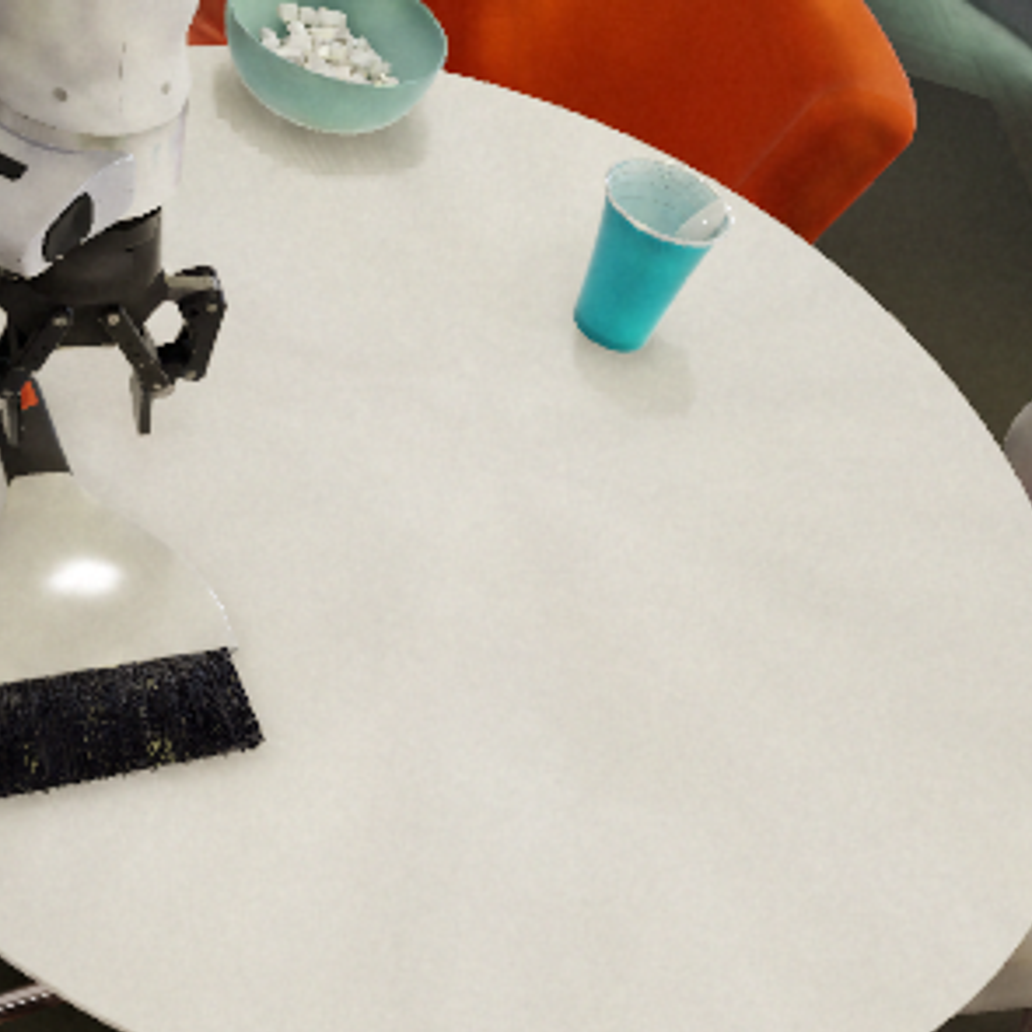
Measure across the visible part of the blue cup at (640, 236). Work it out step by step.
Actual size ~ 13.5 cm
Edge pixels: (577, 321), (691, 171)
Size in the image = sqrt((691 - 577)**2 + (321 - 171)**2) = 188 px
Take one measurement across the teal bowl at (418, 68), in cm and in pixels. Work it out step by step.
Actual size ~ 16.6 cm
Edge pixels: (234, 66), (443, 66)
Size in the image = 443 - 234 = 209 px
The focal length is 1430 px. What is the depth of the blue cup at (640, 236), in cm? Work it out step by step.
Distance = focal length * actual size / size in the image = 1430 * 13.5 / 188 = 102.7 cm
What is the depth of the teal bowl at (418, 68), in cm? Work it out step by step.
Distance = focal length * actual size / size in the image = 1430 * 16.6 / 209 = 113.6 cm
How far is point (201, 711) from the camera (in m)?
0.755
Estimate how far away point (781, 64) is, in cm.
154.0
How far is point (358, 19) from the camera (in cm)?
117.7
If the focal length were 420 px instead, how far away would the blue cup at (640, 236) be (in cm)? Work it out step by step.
Distance = focal length * actual size / size in the image = 420 * 13.5 / 188 = 30.2 cm
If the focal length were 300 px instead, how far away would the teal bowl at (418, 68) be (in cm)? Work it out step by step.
Distance = focal length * actual size / size in the image = 300 * 16.6 / 209 = 23.8 cm
